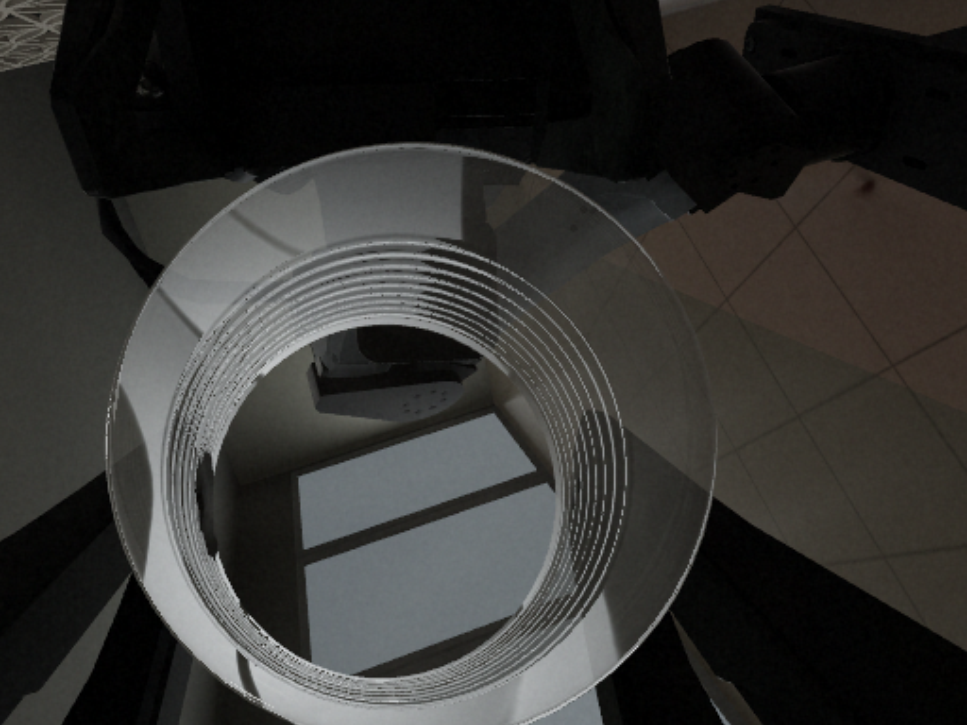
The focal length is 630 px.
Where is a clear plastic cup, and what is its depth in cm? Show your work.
Position in the image: (461, 516)
Opposite edges: (106, 444), (717, 444)
Size in the image = 717 - 106 = 611 px
Physical size: about 4.3 cm
Depth = focal length * physical size / size in the image = 630 * 4.3 / 611 = 4.4 cm
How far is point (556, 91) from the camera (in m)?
0.13
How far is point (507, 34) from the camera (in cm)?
14.9
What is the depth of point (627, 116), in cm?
8.1
